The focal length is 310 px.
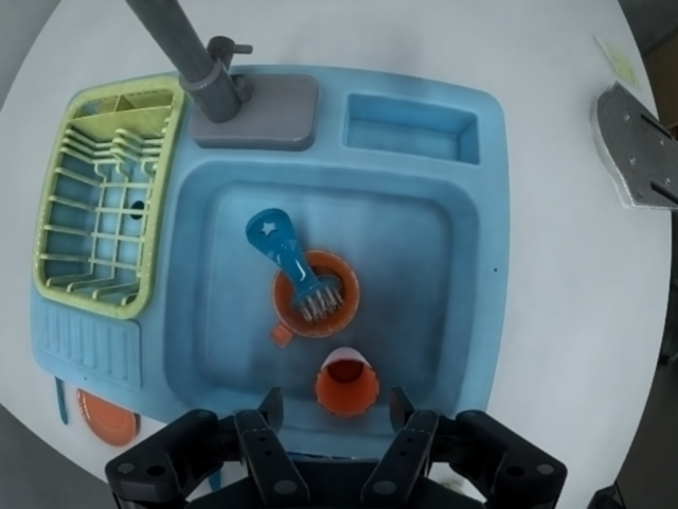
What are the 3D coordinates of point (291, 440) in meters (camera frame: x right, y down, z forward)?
(-0.030, 0.120, 0.176)

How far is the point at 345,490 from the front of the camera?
7.1 cm

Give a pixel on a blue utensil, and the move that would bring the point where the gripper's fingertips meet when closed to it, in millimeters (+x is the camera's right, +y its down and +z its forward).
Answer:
(322, 291), offset (-10, -58, 50)

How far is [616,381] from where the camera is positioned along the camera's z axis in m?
0.27

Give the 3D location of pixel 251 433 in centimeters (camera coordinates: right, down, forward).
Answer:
(-3.0, 6.1, 9.2)

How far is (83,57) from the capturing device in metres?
0.30

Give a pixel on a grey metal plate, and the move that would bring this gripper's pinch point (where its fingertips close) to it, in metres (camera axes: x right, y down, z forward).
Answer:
(623,138), offset (0.376, -0.236, 0.105)

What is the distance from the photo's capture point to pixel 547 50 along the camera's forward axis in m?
0.30

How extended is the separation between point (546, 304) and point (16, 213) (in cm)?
71.7

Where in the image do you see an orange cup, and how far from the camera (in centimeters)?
(337,376), 23.5 centimeters

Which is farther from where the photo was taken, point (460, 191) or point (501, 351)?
point (501, 351)

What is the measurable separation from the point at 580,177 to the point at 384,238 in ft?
0.87

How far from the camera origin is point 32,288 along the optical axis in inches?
7.13

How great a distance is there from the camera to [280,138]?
6.80 inches

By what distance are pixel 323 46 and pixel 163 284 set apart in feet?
0.96

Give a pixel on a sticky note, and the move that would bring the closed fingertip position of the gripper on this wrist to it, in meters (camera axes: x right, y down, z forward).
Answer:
[622, 64], offset (0.477, -0.402, 0.133)

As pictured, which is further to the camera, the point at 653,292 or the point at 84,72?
the point at 84,72

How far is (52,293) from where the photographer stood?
0.17 meters

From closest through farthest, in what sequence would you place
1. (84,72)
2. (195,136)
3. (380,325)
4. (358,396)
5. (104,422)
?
1. (195,136)
2. (358,396)
3. (380,325)
4. (104,422)
5. (84,72)

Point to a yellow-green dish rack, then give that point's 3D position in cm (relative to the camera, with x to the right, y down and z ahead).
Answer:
[121,109], at (-17.9, -11.9, 19.3)

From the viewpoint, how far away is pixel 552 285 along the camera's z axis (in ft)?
0.91

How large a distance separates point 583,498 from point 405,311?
44.7 centimetres
